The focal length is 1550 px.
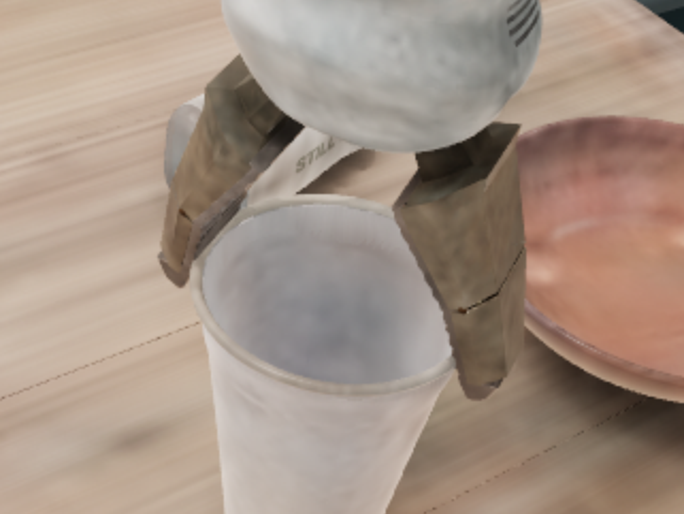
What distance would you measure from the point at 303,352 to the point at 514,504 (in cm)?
12.7

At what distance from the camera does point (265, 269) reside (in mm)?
597

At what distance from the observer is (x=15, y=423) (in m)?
0.677

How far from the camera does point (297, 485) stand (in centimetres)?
56.4

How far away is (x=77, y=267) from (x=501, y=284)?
0.309 meters

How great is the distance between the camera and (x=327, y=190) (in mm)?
833

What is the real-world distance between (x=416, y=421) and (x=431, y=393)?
0.018 metres

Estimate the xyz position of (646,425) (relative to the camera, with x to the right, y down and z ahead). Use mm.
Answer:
(144, 80, 728)

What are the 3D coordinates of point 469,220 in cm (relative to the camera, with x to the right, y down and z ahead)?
(4.0, -1.1, 48.6)

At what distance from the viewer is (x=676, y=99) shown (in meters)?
0.953

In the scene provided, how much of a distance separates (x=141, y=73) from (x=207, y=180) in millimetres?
395

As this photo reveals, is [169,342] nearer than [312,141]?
Yes

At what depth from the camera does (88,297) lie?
744 mm

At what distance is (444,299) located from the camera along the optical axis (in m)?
0.506

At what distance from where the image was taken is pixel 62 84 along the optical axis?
0.875 metres

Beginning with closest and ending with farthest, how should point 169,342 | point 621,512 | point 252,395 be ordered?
point 252,395 < point 621,512 < point 169,342

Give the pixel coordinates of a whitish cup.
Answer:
[337, 348]

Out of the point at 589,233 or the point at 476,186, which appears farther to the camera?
the point at 589,233

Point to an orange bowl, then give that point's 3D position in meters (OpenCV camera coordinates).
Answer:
(638, 295), at (0.152, 0.020, 0.788)
